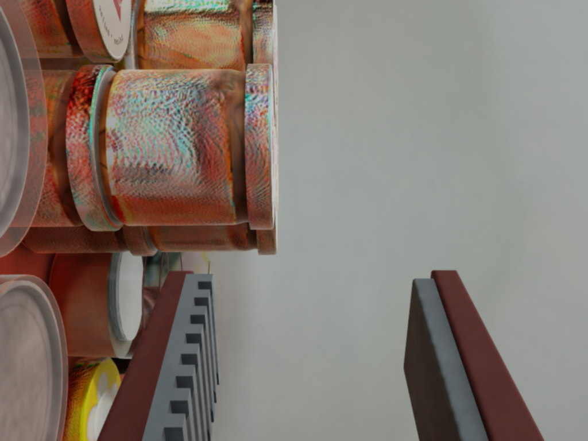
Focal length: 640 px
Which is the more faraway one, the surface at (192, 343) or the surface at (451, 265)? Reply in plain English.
The surface at (451, 265) is further.
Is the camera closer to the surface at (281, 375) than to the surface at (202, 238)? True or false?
False
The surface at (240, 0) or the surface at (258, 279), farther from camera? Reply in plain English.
The surface at (258, 279) lies farther out.
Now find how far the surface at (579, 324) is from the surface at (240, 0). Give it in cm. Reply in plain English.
It's about 53.9 cm.
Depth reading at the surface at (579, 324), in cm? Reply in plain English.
The depth is 71.7 cm.
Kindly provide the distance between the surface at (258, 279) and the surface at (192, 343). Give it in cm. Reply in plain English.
About 63.1 cm.
